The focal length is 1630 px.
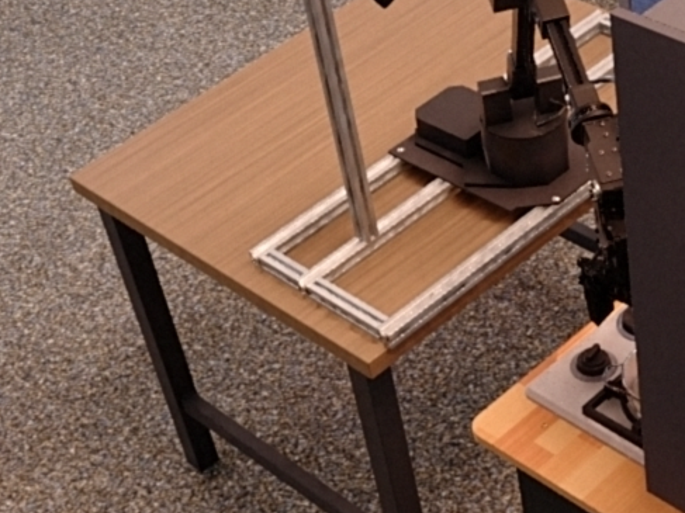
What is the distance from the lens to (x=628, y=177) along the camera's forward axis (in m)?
1.273

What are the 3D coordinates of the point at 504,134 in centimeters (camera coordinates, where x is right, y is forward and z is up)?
(18.0, 181.9, 13.6)

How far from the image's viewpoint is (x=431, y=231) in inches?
73.42

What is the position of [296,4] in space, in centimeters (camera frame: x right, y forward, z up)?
(-9.3, 335.2, 50.9)

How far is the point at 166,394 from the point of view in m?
2.302

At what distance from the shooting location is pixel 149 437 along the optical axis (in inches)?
96.76

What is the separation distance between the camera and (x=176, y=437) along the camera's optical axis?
244.7 centimetres

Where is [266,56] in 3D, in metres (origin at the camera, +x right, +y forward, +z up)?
(-0.100, 2.209, 0.266)

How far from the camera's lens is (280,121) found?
6.845 ft

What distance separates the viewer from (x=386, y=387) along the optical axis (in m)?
1.803

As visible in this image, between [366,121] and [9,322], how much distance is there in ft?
3.042

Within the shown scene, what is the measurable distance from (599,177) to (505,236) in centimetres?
37.8

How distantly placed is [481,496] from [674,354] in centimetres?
93.1

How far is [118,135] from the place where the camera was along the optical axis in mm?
3095

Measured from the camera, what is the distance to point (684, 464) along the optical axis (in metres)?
1.436

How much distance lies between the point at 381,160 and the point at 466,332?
623 mm
